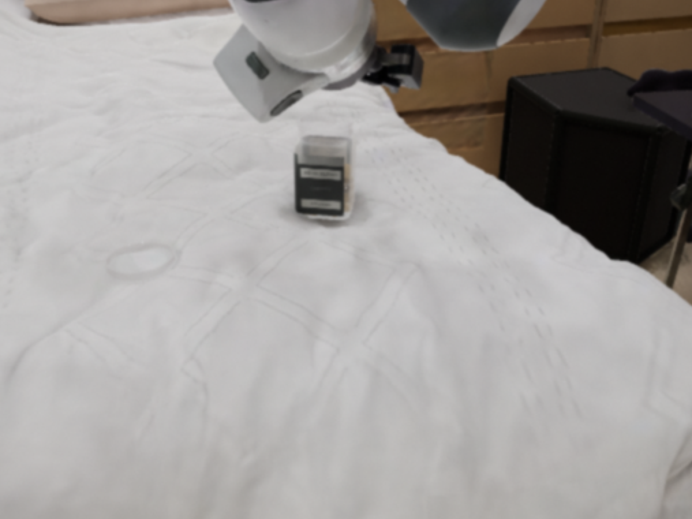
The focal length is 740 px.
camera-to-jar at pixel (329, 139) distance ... 0.81 metres
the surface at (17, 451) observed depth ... 0.53 metres
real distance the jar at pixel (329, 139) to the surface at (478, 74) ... 1.72 metres
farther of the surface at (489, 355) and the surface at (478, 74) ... the surface at (478, 74)
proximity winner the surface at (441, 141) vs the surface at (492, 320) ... the surface at (492, 320)
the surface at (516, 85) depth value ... 2.26 metres
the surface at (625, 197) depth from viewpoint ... 2.02 metres
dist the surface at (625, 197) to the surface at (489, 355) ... 1.55 metres
